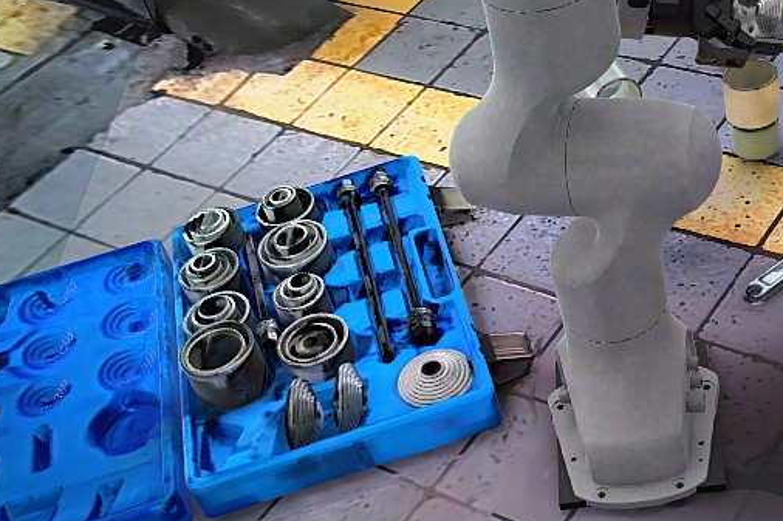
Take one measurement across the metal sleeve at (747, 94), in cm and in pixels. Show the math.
Real size ≈ 6.8 cm
Edges: (724, 97), (779, 91)
Size in the image = √((779 − 724)² + (97 − 91)²) = 55 px
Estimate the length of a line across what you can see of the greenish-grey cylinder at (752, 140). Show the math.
Real size ≈ 6.2 cm
Edges: (732, 142), (781, 138)
Size in the image = √((781 − 732)² + (142 − 138)²) = 49 px
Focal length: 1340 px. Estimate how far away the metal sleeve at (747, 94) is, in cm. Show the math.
Distance from the camera = focal length × real size / size in the image = 1340 × 6.8 / 55 = 165.7 cm
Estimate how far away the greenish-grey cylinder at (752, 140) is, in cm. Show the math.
Distance from the camera = focal length × real size / size in the image = 1340 × 6.2 / 49 = 169.6 cm
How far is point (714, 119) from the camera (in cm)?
180.8
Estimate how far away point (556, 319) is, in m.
1.59
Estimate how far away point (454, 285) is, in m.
1.58
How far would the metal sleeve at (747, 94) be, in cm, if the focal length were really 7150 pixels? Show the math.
Distance from the camera = focal length × real size / size in the image = 7150 × 6.8 / 55 = 884.0 cm
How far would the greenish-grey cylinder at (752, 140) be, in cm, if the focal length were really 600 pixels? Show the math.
Distance from the camera = focal length × real size / size in the image = 600 × 6.2 / 49 = 75.9 cm
